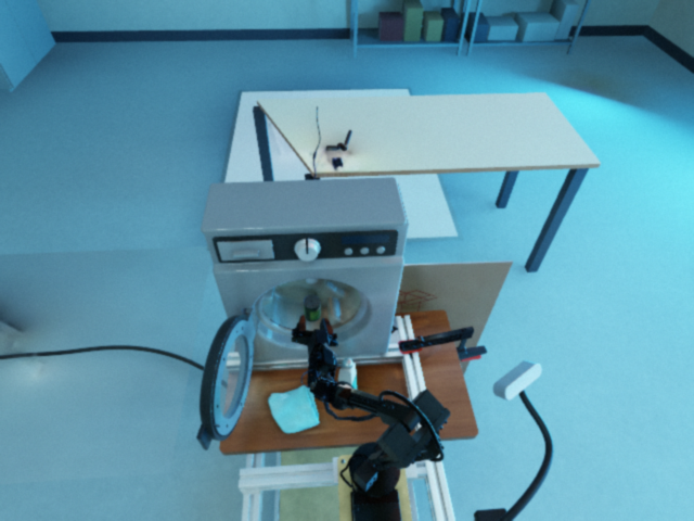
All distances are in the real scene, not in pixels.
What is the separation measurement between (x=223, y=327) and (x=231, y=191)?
26.8 cm

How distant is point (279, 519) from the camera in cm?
145.3

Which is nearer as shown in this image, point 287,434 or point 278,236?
point 278,236

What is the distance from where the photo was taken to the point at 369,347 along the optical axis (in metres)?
1.118

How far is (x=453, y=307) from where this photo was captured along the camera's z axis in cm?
135.4

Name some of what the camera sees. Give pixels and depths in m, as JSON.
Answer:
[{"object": "folded cloth", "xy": [300, 416], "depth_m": 1.059}, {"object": "washing machine soap drawer", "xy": [253, 252], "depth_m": 0.839}, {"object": "grey washing machine door", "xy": [233, 343], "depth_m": 0.887}, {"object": "washing machine dial", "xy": [309, 245], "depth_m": 0.832}, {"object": "green can", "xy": [312, 316], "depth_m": 1.112}]

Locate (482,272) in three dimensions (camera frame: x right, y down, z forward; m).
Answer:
(0.379, 0.035, 1.239)

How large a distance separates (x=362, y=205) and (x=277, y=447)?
595 mm

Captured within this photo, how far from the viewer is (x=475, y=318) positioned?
1406 millimetres

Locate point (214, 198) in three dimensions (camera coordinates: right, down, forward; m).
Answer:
(-0.261, -0.123, 0.866)

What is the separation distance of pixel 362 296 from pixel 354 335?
124 millimetres

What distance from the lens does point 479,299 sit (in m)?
1.330

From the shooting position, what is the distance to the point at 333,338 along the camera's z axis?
94.5cm

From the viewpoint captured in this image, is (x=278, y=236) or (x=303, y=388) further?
(x=303, y=388)

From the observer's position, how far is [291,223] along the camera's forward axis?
32.34 inches

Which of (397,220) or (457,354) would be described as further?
(457,354)

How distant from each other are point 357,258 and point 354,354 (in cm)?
34.4

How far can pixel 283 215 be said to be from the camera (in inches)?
32.89
